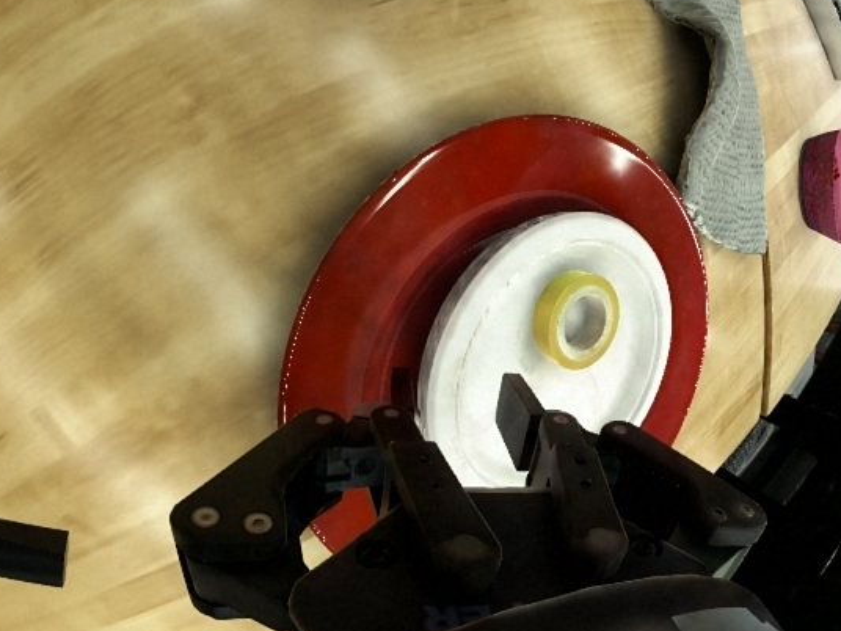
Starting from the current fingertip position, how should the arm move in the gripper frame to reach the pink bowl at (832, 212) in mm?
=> right: 386, up: 102, forward: 114
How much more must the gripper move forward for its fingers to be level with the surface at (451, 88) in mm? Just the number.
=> 38
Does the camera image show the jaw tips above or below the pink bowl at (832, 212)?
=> below
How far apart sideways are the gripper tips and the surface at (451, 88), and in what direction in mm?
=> right: 2
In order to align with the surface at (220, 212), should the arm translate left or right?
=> left
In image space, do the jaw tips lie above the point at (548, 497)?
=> yes
